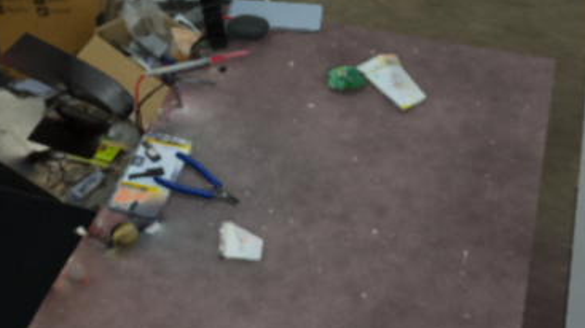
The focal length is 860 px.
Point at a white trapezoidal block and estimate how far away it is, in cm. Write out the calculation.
Location: (244, 246)
Opposite edges: (220, 239), (262, 242)
Apparent size = √((262 − 220)² + (242 − 239)²) = 42 px
Real size ≈ 5.7 cm
Depth = focal length × real size ÷ apparent size = 860 × 5.7 ÷ 42 = 116.7 cm
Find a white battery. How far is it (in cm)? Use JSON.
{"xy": [391, 77], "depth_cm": 134.5}
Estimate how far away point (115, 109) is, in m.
1.449
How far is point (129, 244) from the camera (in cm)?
115.6
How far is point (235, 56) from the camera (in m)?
1.382
